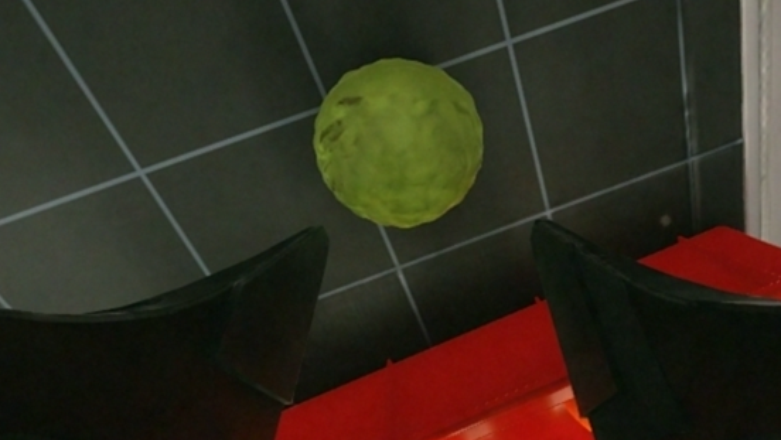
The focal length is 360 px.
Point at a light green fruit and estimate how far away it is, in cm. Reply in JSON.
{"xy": [415, 118], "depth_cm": 13.1}
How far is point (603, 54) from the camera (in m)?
0.206
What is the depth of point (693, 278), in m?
0.220
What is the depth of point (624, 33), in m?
0.204
